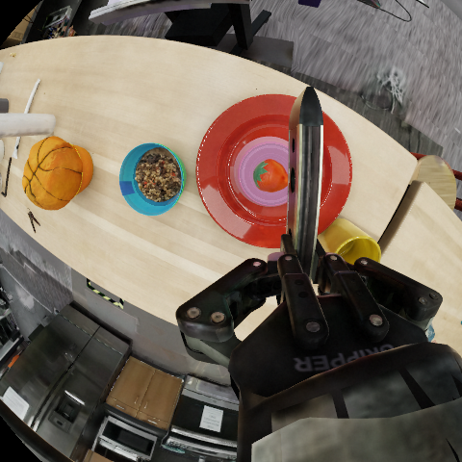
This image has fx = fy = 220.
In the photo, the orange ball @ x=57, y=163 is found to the left of the gripper.
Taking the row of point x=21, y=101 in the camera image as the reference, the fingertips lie below it.
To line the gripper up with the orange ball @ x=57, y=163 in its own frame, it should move 35.9 cm to the left and 8.8 cm up.
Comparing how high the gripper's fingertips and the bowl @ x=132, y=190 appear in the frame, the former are lower.
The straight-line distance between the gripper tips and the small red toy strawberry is 12.5 cm.
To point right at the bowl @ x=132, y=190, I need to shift 25.3 cm to the left and 1.4 cm up.
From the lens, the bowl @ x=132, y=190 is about 34.0 cm away.
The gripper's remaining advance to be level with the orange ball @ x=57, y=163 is 10.9 cm.
